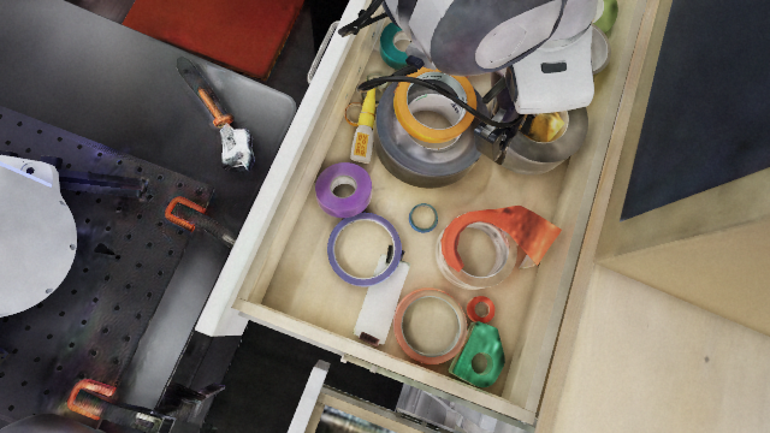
Prompt: Tell me the actual length of the red tape dispenser seen at x=448, y=257.
Response: Somewhere around 14.2 cm.

Prompt: How wide is the small green dispenser seen at x=477, y=332 where the fingers would close on it?
Response: Approximately 5.4 cm.

Prompt: Determine whether the red tape dispenser seen at x=448, y=257 is narrower than 19 cm. Reply YES or NO.
Response: YES.

